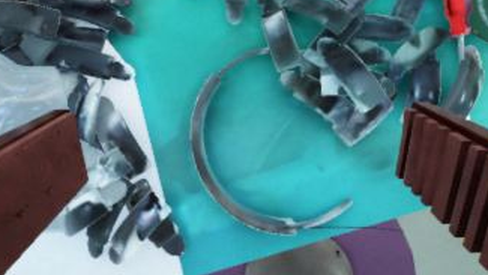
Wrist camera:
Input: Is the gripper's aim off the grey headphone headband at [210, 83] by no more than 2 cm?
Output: no
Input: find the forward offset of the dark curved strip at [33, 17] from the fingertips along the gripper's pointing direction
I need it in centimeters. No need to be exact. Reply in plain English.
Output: Looking down the gripper's axis, the fingertips are behind the dark curved strip at [33, 17] by 18 cm.
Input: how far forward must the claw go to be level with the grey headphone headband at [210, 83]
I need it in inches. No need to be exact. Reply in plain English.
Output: In the pointing direction, the distance still to close between the jaws and the grey headphone headband at [210, 83] is 7 in.
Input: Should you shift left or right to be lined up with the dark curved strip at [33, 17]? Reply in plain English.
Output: Aligning the TCP with the dark curved strip at [33, 17] requires a shift to the left.
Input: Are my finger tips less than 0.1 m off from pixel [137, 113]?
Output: no
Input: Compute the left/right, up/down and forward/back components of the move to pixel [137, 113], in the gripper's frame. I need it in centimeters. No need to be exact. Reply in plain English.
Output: Using the gripper's own axes, the move from the fingertips to pixel [137, 113] is 10 cm left, 6 cm down and 19 cm forward.
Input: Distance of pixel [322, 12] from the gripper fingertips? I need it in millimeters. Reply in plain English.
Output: The Euclidean distance from the gripper fingertips to pixel [322, 12] is 210 mm.
